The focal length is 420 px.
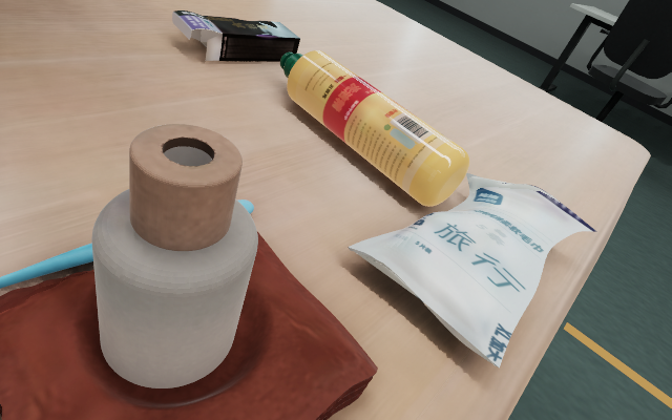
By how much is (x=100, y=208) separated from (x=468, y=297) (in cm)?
23.9

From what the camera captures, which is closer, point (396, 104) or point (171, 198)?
point (171, 198)

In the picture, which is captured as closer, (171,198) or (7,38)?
(171,198)

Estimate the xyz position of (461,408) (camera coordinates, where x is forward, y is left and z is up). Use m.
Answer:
(0.232, -0.070, -0.111)

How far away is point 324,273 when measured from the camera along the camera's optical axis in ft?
0.91

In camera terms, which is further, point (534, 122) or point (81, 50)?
point (534, 122)

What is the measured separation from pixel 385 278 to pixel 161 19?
0.45m

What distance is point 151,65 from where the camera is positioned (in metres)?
0.42

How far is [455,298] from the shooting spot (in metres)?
0.26

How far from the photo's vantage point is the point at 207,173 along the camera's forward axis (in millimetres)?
139

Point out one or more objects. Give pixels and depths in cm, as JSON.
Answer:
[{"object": "whitish-grey bottle", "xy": [175, 345], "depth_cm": 16.7}, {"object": "yellow bottle", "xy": [396, 144], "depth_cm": 35.6}, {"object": "black box", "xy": [229, 35], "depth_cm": 46.7}, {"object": "light blue toothbrush", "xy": [86, 253], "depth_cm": 22.4}, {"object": "white packet", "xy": [495, 282], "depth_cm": 27.6}]

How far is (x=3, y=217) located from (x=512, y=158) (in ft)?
1.66

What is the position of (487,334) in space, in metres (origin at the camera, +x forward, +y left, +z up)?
(0.249, -0.091, -0.074)

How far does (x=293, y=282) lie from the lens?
0.24 m

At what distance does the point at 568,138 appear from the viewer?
65.0 cm

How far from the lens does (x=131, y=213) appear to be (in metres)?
0.15

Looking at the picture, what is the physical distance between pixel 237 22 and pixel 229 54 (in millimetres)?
49

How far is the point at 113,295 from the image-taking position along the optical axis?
15.2 cm
